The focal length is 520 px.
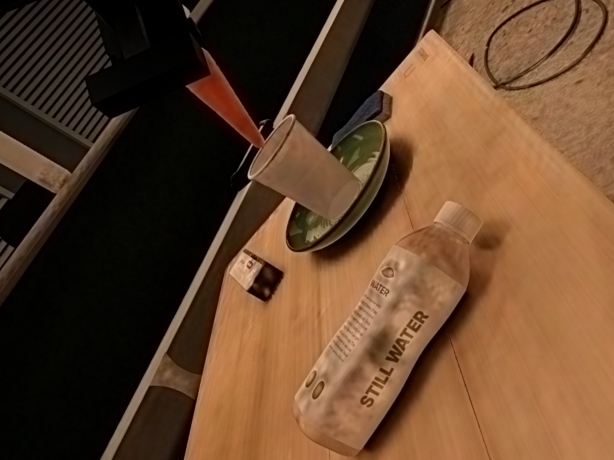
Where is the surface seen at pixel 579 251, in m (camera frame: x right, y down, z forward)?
(0.177, 0.014, 0.329)

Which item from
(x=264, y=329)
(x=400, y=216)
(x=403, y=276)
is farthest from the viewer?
(x=264, y=329)

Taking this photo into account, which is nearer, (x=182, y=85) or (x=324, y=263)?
(x=182, y=85)

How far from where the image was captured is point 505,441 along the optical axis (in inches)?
11.69

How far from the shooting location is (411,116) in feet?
2.24

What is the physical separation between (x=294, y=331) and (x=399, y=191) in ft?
0.68

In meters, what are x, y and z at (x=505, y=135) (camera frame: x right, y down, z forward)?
(0.184, -0.088, 0.475)

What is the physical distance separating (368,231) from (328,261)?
7.4 centimetres

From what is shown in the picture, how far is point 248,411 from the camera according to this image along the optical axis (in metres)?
0.60

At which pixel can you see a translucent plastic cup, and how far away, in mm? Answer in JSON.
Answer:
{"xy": [285, 168], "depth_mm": 612}

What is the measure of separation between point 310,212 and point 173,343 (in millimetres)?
574

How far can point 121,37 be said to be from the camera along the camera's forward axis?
414 mm

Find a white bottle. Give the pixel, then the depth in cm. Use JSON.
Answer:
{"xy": [410, 272], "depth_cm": 37.9}

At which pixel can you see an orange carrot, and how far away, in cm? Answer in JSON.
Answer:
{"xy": [229, 103], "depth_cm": 57.9}

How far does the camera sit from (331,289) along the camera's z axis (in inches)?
23.65

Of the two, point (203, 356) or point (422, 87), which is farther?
point (203, 356)

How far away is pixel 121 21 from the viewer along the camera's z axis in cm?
41.8

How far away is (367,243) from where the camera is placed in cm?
58.7

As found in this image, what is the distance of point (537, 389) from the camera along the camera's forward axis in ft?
0.98

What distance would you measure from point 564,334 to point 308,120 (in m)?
1.31
